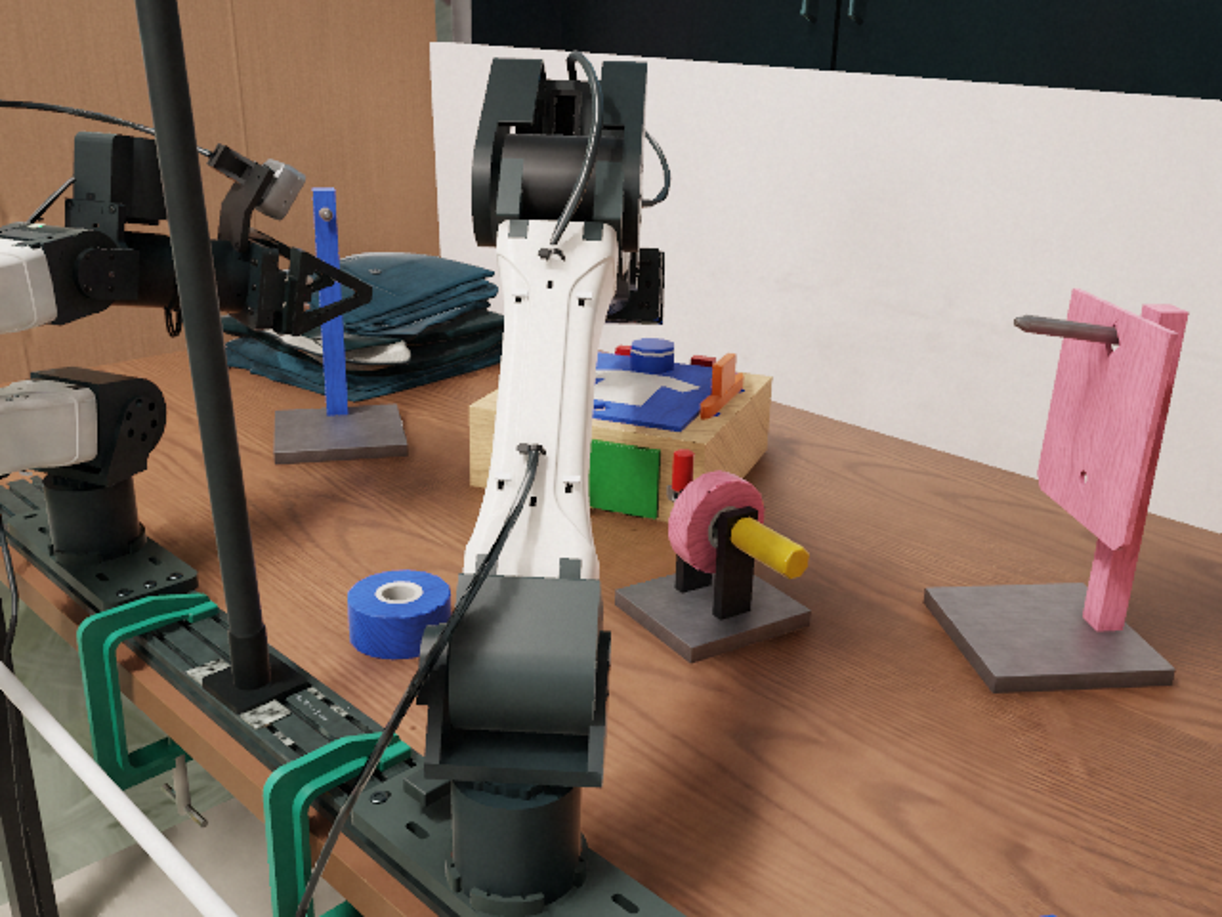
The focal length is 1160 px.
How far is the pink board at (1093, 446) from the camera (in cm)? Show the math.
Real size ≈ 15.1 cm
Endpoints: (1077, 521), (1125, 309)
Size in the image = sqrt((1125 - 1077)^2 + (521 - 309)^2) = 217 px
Depth = focal length * real size / size in the image = 1160 * 15.1 / 217 = 80.7 cm
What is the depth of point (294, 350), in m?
1.388
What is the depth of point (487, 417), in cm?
107.1
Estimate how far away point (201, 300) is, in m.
0.632
